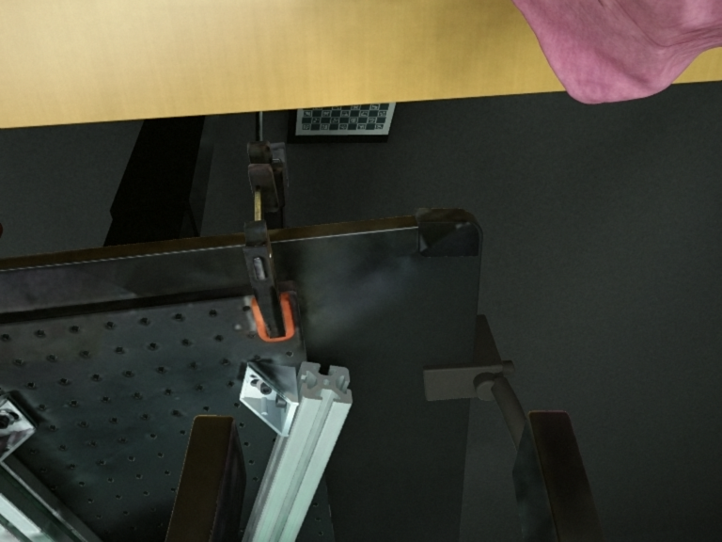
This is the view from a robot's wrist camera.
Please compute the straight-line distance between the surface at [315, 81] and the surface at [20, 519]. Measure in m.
Just about 0.433 m.
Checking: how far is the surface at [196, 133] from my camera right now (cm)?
79.9 cm from the camera.
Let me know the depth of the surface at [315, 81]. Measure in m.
Its depth is about 0.496 m.
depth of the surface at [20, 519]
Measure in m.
Close to 0.549 m.
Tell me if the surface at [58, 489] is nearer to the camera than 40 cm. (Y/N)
N.
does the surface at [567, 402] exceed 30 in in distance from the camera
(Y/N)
Y.
